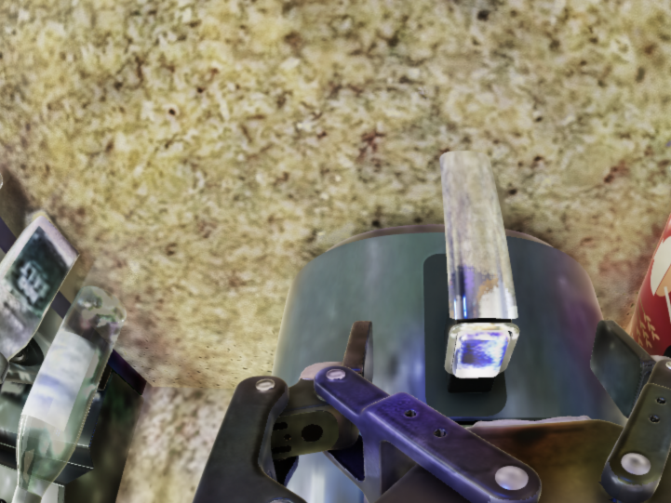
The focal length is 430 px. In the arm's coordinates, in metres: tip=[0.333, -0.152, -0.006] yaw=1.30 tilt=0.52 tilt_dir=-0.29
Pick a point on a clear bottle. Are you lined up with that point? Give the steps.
Clear bottle: at (74, 338)
Where the gripper would land: (480, 305)
Error right in the picture ≈ -0.373 m
Error up in the picture ≈ -0.165 m
Picture right, in the arm's axes = (cos(yaw), sin(yaw)) = (cos(1.30), sin(1.30)) = (0.267, 0.964)
Picture up, in the arm's axes = (-sin(yaw), cos(yaw)) = (-0.964, 0.267)
Move = error right · picture right + error up · picture up = -0.373 · (0.267, 0.964) + (-0.165) · (-0.964, 0.267) = (0.059, -0.404) m
Target = tip + move = (0.333, -0.152) + (0.059, -0.404) = (0.392, -0.556) m
Length of the move = √(0.059² + (-0.404)²) = 0.408 m
Lined up (within 0.02 m)? 0.408 ≥ 0.02, so no
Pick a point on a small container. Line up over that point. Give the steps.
Small container: at (9, 332)
Where the gripper would land: (480, 305)
Error right in the picture ≈ -0.381 m
Error up in the picture ≈ -0.090 m
Picture right, in the arm's axes = (cos(yaw), sin(yaw)) = (cos(1.30), sin(1.30)) = (0.267, 0.964)
Picture up, in the arm's axes = (-sin(yaw), cos(yaw)) = (-0.964, 0.267)
Move = error right · picture right + error up · picture up = -0.381 · (0.267, 0.964) + (-0.090) · (-0.964, 0.267) = (-0.015, -0.391) m
Target = tip + move = (0.333, -0.152) + (-0.015, -0.391) = (0.318, -0.543) m
Length of the move = √((-0.015)² + (-0.391)²) = 0.391 m
Lined up already (within 0.02 m)? 0.391 ≥ 0.02, so no
